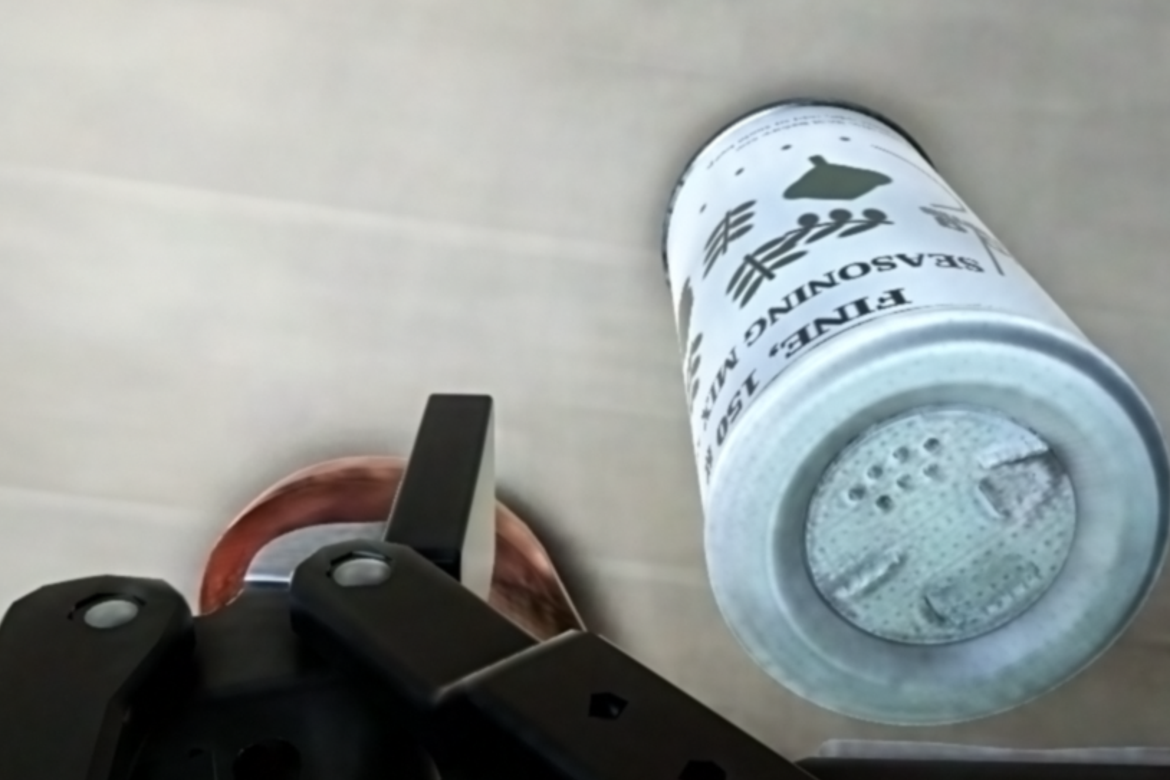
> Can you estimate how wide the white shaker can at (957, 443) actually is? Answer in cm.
4.8 cm
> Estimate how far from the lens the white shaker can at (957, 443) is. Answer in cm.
14.3 cm
